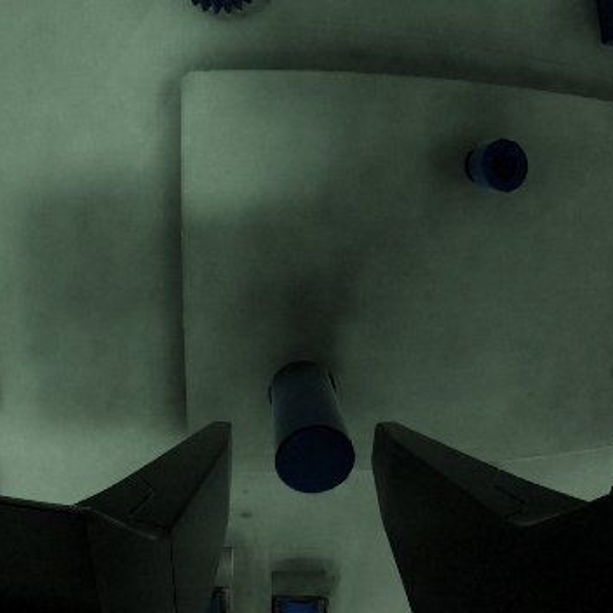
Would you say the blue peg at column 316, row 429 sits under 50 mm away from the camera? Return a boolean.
False

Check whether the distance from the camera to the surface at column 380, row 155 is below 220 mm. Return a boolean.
True

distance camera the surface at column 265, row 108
118 mm.

